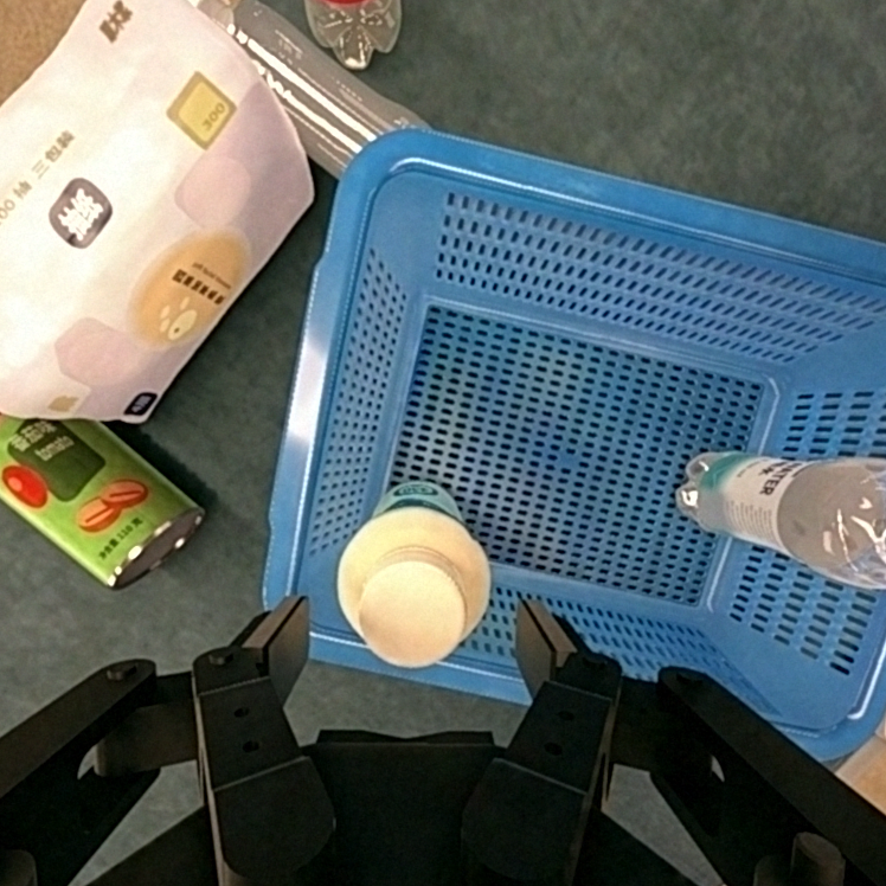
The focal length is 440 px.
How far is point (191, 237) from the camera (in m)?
0.23
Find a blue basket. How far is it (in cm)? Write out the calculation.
Position in the image: (409, 204)
Endpoints: (584, 635), (694, 195)
Size in the image = √((694 − 584)² + (635 − 195)²) = 454 px
Real size ≈ 25.9 cm
Distance = focal length × real size ÷ size in the image = 440 × 25.9 ÷ 454 = 25.1 cm
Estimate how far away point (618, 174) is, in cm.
30.2
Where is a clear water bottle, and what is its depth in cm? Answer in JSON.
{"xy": [797, 502], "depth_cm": 21.3}
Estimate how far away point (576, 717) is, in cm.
7.3
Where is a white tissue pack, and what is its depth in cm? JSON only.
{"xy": [61, 270], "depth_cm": 20.0}
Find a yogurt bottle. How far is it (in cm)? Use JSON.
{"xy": [410, 525], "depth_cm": 17.7}
